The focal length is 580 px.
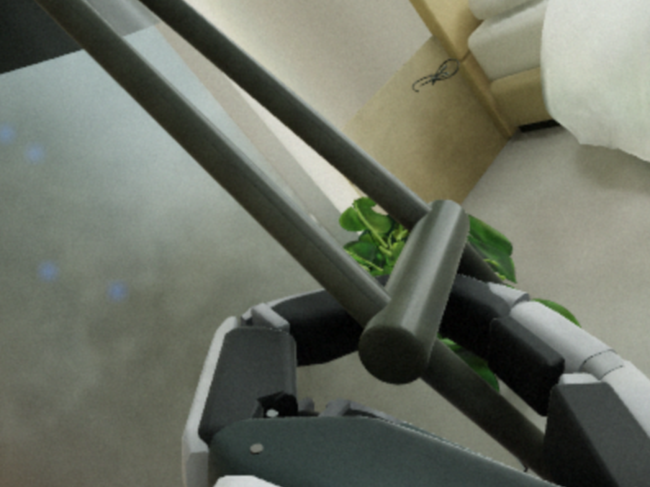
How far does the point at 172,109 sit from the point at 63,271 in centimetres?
67.0

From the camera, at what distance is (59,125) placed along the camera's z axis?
0.745 m

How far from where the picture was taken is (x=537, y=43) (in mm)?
1859

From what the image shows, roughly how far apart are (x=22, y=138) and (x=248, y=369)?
2.333 feet

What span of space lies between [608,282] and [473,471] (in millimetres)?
1449

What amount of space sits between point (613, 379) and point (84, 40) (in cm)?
15.3

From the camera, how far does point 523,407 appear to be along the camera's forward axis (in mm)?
1290

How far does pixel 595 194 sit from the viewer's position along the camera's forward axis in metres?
1.656

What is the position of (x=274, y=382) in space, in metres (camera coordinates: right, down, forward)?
(-0.009, 0.027, 0.120)

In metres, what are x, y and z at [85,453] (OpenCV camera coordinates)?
(-0.288, 0.252, 0.773)

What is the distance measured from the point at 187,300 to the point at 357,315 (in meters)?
0.722

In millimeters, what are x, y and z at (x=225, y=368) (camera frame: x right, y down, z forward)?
(-20, 25, 124)

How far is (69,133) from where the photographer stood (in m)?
0.751

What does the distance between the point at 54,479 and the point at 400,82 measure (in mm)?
1638

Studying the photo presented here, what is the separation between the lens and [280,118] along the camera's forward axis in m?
0.176

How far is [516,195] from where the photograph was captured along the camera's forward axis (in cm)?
194.5

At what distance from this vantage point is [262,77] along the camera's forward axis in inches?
6.90

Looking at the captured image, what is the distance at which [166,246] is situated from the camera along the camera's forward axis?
2.662 ft
